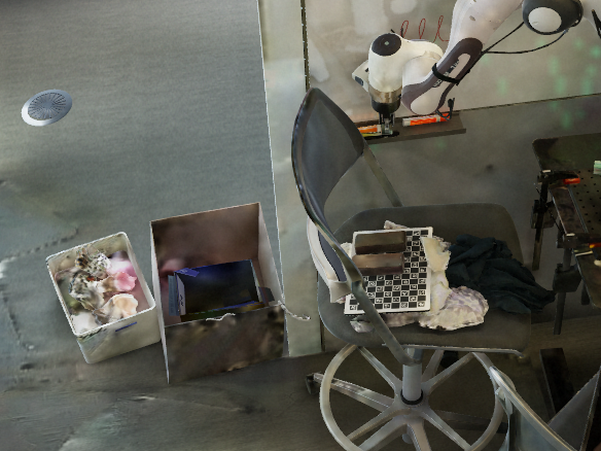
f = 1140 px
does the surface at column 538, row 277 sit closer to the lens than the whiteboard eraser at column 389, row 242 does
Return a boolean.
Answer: false
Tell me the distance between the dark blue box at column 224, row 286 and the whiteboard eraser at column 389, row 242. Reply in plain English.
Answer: About 3.0 ft apart.
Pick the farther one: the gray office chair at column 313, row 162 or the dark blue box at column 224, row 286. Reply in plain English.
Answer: the dark blue box
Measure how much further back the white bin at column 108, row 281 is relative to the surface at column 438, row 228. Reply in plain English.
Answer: Estimated 2.5 ft.
